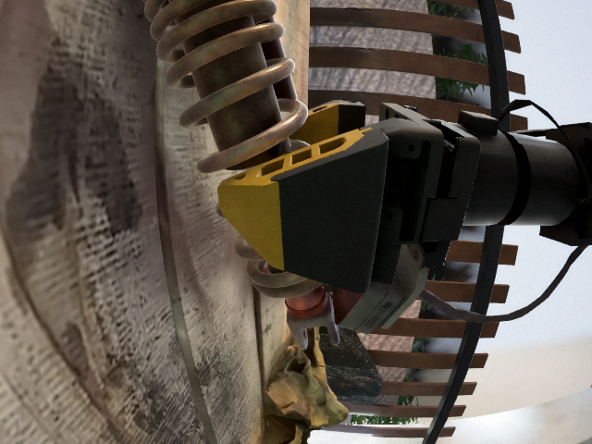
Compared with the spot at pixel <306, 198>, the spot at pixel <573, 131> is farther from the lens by 30 mm.
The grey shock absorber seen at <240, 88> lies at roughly 99 mm from the camera.
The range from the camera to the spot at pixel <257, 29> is 93 mm.
